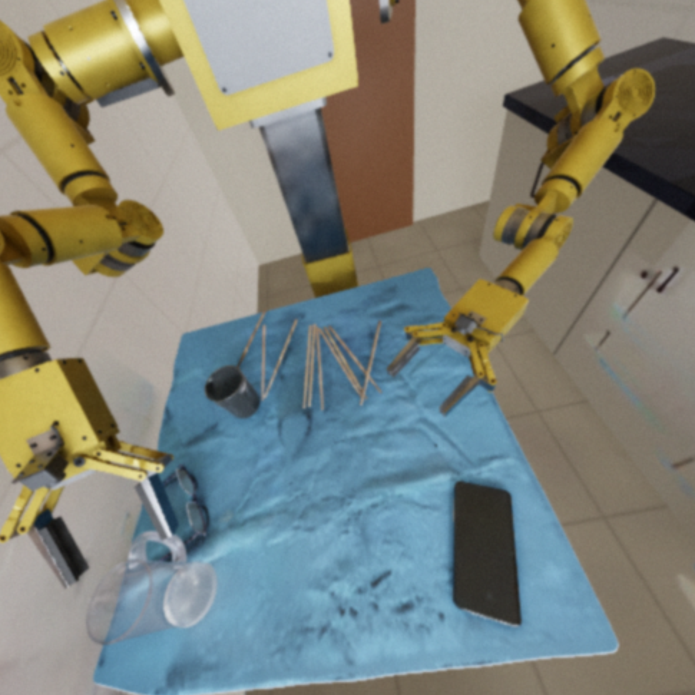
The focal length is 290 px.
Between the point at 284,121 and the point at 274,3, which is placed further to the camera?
the point at 284,121

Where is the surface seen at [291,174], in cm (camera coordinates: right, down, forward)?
(-14.0, -41.9, 71.8)

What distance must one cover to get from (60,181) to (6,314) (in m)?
0.362

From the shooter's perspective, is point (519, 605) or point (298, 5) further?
point (298, 5)

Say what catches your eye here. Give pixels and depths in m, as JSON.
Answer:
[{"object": "eyeglasses", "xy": [184, 473], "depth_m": 0.543}, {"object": "black smartphone", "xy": [475, 520], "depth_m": 0.434}, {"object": "dark grey cup", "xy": [222, 391], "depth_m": 0.611}, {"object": "clear mug", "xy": [121, 612], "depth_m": 0.360}]

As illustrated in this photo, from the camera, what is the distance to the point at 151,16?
1.686 ft

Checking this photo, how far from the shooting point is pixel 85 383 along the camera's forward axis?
0.293 m

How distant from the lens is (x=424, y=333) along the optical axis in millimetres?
485

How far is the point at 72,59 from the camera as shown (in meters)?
0.502

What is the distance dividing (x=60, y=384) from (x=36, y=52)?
63.4 centimetres

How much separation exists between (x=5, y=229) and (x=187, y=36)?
0.462 m

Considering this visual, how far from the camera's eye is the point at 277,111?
0.613m

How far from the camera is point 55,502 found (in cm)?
29.2

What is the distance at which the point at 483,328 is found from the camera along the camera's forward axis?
1.475 feet

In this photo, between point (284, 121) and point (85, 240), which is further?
point (284, 121)

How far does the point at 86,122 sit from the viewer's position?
0.613m

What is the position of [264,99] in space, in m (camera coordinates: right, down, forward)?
(-0.170, -0.496, 0.595)
